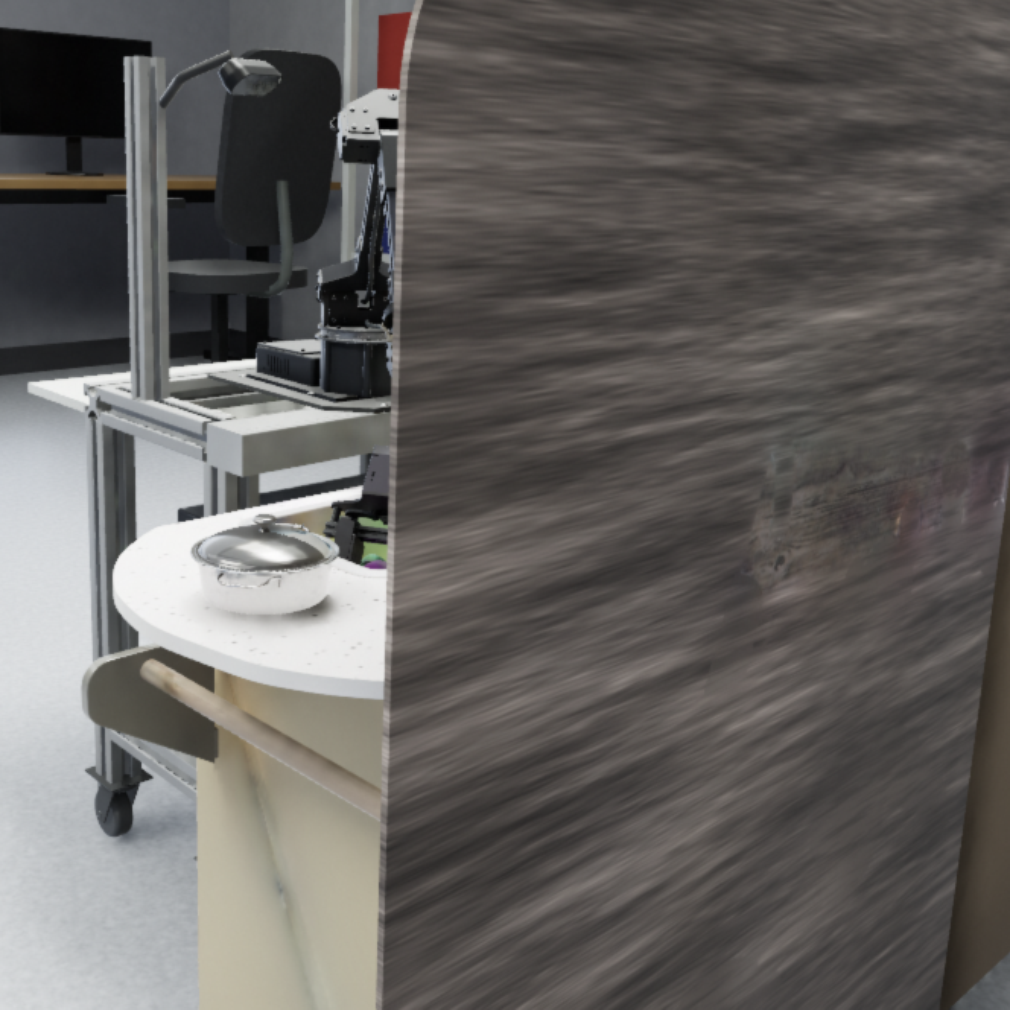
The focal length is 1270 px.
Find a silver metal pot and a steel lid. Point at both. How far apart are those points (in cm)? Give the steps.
Silver metal pot: pixel (297, 583), depth ≈ 81.3 cm
Steel lid: pixel (242, 543), depth ≈ 82.4 cm
Gap in the image plane ≈ 4.4 cm
Depth gap = 82.4 - 81.3 = 1.1 cm
Total distance = √(gap in the image plane² + depth gap²) = √(4.4² + 1.1²) = 4.5 cm
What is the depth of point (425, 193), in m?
0.609
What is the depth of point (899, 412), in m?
0.987
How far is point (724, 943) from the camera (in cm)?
94.4
